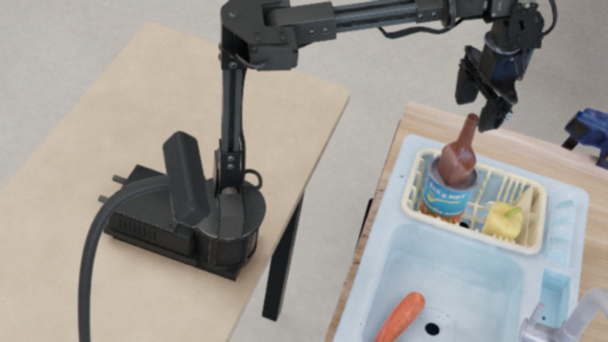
Q1. Give me the depth of the blue clamp seen at (596, 125). Round it.
A1. I'd estimate 124 cm.

Q2. Give me the depth of the spot at (242, 9). Round it.
A2. I'd estimate 84 cm.

Q3. Give me the depth of the orange red carrot seen at (403, 319). Round it.
A3. I'd estimate 99 cm.

Q4. Give me the depth of the yellow dish rack seen at (529, 207). Round it.
A4. I'd estimate 108 cm.

